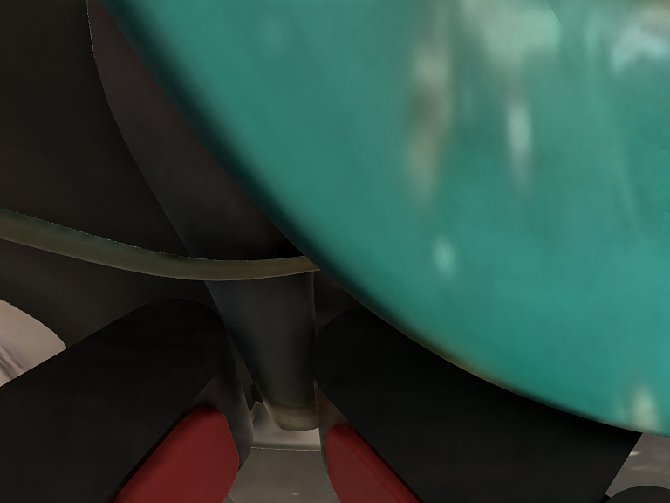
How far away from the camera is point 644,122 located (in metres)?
0.08

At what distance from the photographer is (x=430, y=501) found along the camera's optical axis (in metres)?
0.09

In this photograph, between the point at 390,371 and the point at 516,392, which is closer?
the point at 516,392

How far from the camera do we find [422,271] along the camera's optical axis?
0.212 ft

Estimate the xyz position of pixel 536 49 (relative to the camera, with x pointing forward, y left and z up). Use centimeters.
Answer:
(7.2, -2.5, 2.5)

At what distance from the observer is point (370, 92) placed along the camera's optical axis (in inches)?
2.15

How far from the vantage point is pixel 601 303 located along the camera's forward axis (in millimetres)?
79

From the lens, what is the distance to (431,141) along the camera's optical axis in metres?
0.06

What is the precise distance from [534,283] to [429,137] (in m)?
0.03

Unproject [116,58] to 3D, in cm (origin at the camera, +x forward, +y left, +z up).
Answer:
(7.2, 2.8, 2.5)

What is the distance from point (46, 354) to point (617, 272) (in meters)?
0.13

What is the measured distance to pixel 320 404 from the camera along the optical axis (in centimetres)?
10.6

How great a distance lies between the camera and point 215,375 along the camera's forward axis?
10.4 centimetres

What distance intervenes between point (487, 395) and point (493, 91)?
5.5 centimetres

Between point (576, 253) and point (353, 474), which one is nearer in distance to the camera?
point (576, 253)

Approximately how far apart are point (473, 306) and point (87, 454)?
6.9 centimetres

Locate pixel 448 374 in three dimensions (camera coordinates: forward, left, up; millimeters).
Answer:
(103, -21, -22)

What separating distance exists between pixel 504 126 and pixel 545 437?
0.05 metres

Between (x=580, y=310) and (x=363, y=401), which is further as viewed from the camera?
(x=363, y=401)

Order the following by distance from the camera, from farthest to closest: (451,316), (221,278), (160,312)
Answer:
1. (160,312)
2. (221,278)
3. (451,316)

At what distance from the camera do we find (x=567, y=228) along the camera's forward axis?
7.6 cm

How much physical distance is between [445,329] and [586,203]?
2.8cm

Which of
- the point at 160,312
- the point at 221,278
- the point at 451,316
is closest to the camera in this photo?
the point at 451,316
